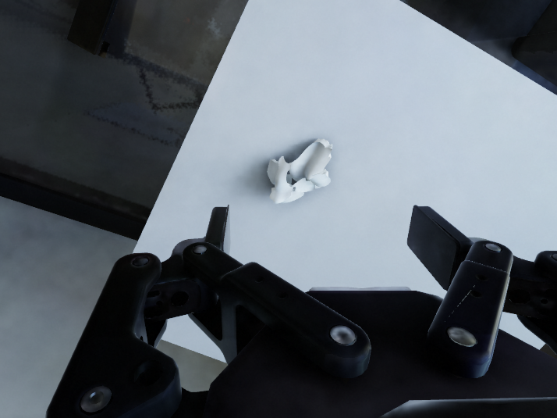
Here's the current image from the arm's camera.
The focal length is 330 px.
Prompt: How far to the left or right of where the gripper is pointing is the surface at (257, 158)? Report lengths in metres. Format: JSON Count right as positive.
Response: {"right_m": -0.029}

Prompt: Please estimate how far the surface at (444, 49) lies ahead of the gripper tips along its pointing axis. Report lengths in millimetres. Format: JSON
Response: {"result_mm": 107}

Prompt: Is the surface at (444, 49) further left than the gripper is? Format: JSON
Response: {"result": false}

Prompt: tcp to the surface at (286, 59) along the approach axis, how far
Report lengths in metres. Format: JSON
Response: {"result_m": 0.108}

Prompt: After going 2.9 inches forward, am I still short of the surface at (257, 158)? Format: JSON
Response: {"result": true}

